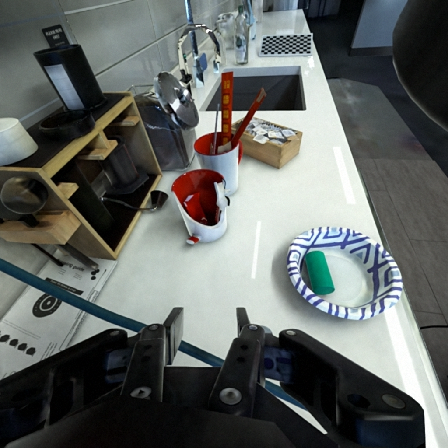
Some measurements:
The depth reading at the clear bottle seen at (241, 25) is 104.8 cm.
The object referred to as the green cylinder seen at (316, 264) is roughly 6.7 cm long.
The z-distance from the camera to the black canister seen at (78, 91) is 35.0 cm.
